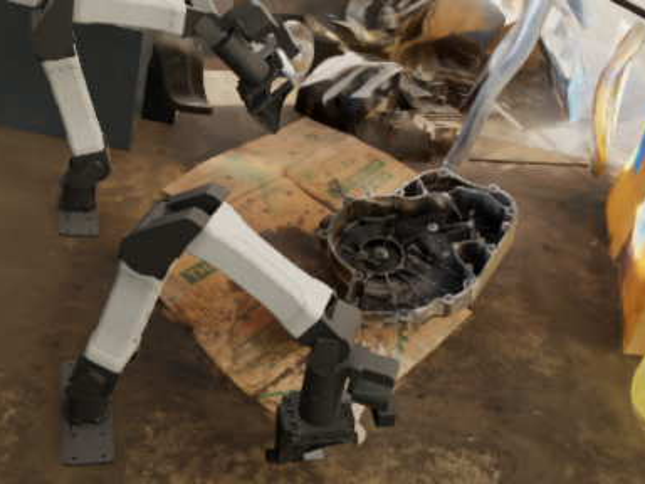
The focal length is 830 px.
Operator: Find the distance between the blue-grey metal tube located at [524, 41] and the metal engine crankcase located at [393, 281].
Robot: 0.68 m
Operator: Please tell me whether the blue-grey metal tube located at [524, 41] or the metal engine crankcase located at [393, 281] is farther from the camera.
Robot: the blue-grey metal tube
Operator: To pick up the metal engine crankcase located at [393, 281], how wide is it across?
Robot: 0.37 m
